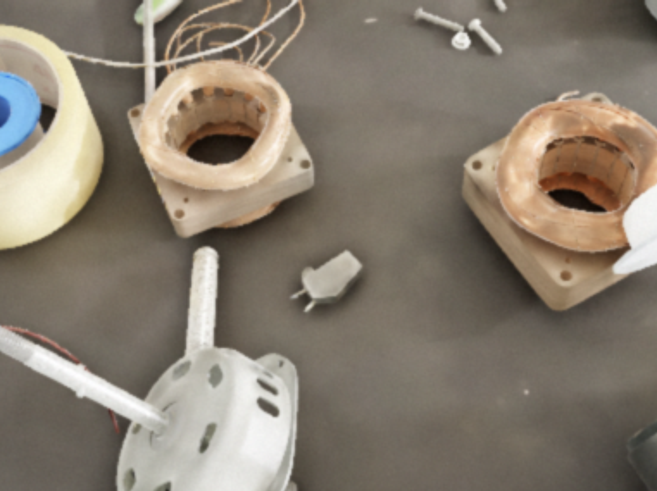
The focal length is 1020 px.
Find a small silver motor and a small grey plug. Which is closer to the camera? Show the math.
Small silver motor: pixel (173, 441), depth ≈ 38.0 cm
Small grey plug: pixel (326, 286), depth ≈ 46.2 cm
Compare the depths: 38.0 < 46.2
Closer to the camera: small silver motor
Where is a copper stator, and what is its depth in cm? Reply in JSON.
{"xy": [568, 149], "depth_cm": 46.0}
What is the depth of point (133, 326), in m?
0.466
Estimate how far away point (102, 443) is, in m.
0.440
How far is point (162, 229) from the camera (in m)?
0.490
